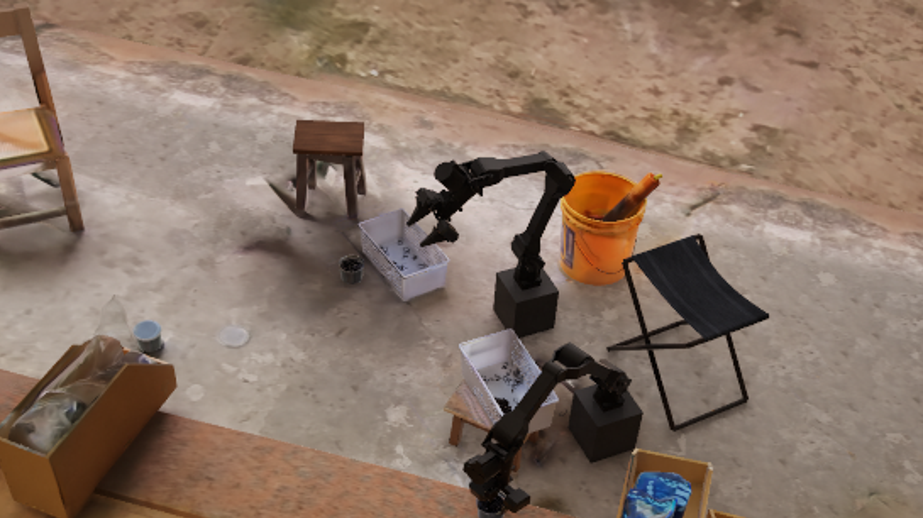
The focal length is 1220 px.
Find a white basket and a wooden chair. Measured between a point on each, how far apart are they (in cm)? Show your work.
White basket: pixel (392, 229), depth: about 389.8 cm
Wooden chair: pixel (4, 141), depth: about 366.4 cm
Gap in the image plane: about 116.1 cm
Depth gap = 389.8 - 366.4 = 23.4 cm
Distance = sqrt(gap in the image plane^2 + depth gap^2) = sqrt(116.1^2 + 23.4^2) = 118.4 cm
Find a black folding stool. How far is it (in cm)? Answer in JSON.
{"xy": [690, 295], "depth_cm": 335.8}
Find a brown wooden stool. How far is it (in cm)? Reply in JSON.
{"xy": [319, 148], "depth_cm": 379.5}
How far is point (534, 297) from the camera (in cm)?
357.6
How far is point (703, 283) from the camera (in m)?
3.392
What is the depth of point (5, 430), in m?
2.920
